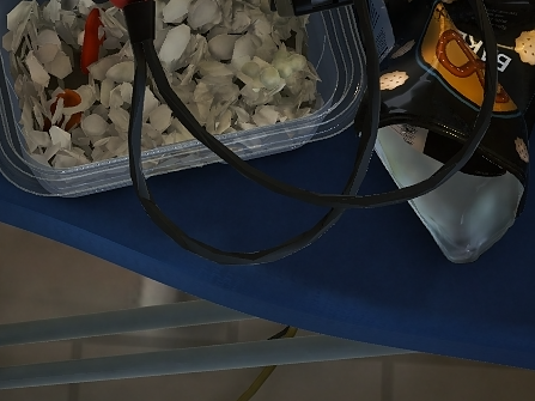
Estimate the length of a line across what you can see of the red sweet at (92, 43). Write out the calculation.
Actual span ≈ 2.9 cm
Opposite edges: (90, 64), (97, 8)
Apparent span = √((97 − 90)² + (64 − 8)²) = 56 px
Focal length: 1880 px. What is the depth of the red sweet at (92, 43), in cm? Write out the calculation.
Depth = focal length × actual span ÷ apparent span = 1880 × 2.9 ÷ 56 = 97.4 cm
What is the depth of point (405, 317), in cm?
94.4
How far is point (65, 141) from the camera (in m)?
0.93
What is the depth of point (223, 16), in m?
0.96
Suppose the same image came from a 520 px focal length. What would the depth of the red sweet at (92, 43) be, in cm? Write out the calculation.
Depth = focal length × actual span ÷ apparent span = 520 × 2.9 ÷ 56 = 26.9 cm
